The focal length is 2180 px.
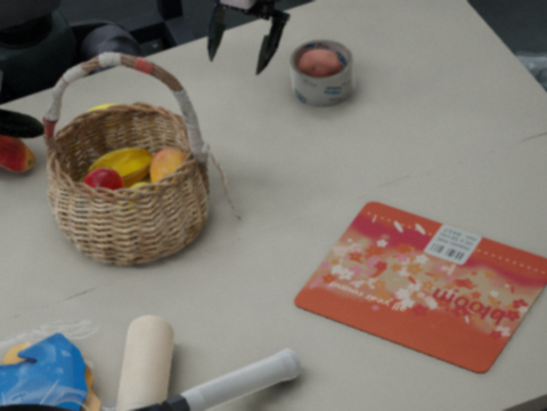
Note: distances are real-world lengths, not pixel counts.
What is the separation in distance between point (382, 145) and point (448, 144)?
0.087m

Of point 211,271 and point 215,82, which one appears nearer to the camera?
point 211,271

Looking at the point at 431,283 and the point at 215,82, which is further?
the point at 215,82

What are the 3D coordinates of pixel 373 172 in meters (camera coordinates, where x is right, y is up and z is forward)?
(0.130, 0.042, 2.849)

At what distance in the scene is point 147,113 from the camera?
9.749ft

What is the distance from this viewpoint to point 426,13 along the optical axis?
308.2 centimetres

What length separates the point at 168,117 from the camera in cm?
280.3

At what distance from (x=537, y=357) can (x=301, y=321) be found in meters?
0.291

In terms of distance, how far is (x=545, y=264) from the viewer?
8.860 feet

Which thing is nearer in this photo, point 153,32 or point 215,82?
point 215,82

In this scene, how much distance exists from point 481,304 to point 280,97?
47.9cm

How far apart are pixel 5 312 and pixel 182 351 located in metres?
0.240

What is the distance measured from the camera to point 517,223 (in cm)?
276.0

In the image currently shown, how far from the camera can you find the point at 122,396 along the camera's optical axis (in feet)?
8.303

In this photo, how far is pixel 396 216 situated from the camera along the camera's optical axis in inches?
109.58

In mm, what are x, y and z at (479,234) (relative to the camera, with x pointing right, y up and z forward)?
(260, -37, 2751)

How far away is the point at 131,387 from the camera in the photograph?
2532 millimetres
